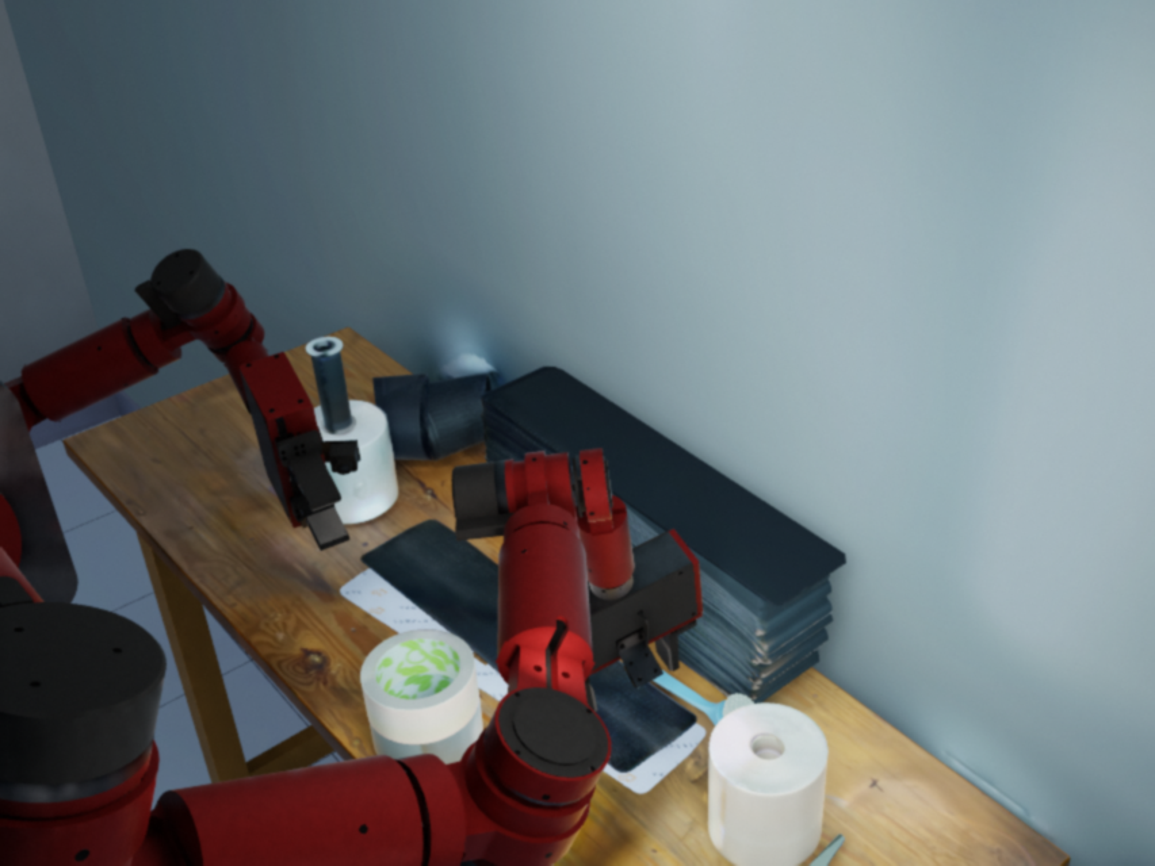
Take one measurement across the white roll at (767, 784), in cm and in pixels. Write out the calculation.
Actual size ≈ 10.1 cm
Endpoints: (708, 784), (825, 784)
Size in pixels = 825 − 708 = 117 px
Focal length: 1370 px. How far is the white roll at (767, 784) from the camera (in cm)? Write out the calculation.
Distance from the camera = focal length × actual size ÷ size in pixels = 1370 × 10.1 ÷ 117 = 118.3 cm
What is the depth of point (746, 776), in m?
1.16
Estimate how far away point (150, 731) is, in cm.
65.9
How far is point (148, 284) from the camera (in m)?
1.33
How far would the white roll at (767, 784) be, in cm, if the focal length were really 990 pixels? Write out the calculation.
Distance from the camera = focal length × actual size ÷ size in pixels = 990 × 10.1 ÷ 117 = 85.5 cm
